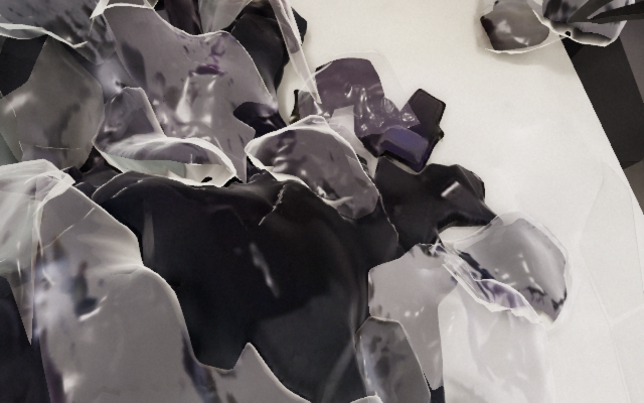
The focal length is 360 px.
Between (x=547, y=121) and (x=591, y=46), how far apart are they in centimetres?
87.5

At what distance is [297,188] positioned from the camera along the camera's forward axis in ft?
0.840

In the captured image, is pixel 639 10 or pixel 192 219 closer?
pixel 192 219

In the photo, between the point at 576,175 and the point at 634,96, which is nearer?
the point at 576,175

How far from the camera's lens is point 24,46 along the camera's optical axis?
27.0cm

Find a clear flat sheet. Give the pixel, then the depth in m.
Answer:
(609, 208), 0.363 m

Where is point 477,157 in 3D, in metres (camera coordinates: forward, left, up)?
(0.396, -0.173, 0.049)

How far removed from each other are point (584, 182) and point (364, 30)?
308mm

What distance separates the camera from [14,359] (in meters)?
0.145

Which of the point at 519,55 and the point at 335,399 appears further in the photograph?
the point at 519,55

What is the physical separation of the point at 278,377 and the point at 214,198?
114 mm

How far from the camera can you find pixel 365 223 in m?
0.282

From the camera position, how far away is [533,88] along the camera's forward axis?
0.421 meters

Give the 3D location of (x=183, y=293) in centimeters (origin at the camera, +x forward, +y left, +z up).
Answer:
(18.4, 7.2, -4.8)

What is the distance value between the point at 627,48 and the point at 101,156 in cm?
174.8

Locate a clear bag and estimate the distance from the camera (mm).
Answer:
(434, 288), 292 mm

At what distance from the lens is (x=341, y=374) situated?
221mm

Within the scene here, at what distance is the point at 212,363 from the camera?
0.182 m

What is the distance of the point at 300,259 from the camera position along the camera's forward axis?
0.216 m

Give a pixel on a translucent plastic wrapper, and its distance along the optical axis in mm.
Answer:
(137,150), 218 mm
